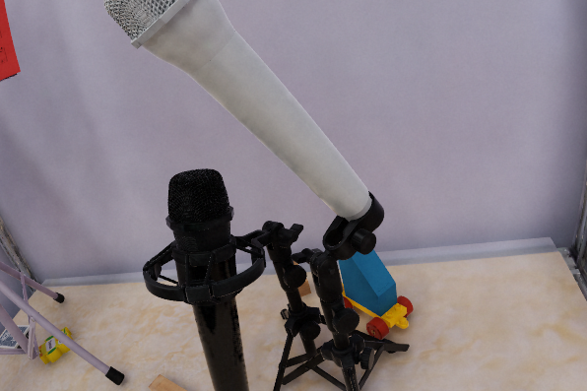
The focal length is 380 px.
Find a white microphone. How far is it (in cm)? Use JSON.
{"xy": [137, 3], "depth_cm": 13.0}
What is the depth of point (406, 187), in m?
0.542
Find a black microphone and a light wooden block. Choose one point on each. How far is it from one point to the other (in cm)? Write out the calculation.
Black microphone: pixel (223, 331), depth ~ 29.3 cm
Light wooden block: pixel (158, 387), depth ~ 44.6 cm
Offset in the image plane ~ 17.5 cm
Depth offset = 44.6 - 29.3 = 15.3 cm
Total distance = sqrt(offset in the image plane**2 + depth offset**2) = sqrt(17.5**2 + 15.3**2) = 23.2 cm
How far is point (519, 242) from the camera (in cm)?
55.9
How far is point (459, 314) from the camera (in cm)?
47.0
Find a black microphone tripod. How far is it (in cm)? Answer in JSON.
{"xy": [278, 246], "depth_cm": 34.5}
